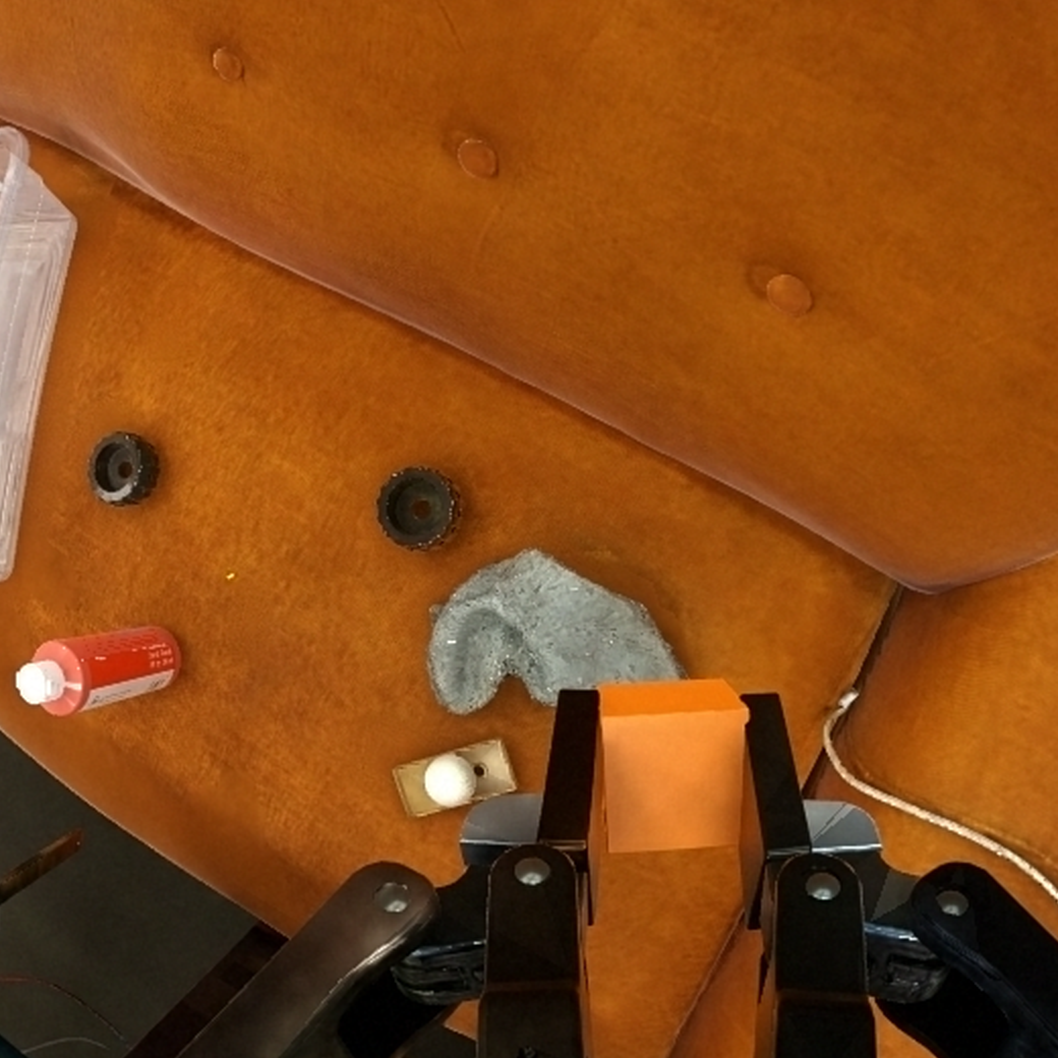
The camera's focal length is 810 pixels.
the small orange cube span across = 0.9 in.
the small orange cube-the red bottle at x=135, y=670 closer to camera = The small orange cube.
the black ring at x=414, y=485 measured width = 2.4 in.
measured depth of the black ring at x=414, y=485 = 22.3 in.
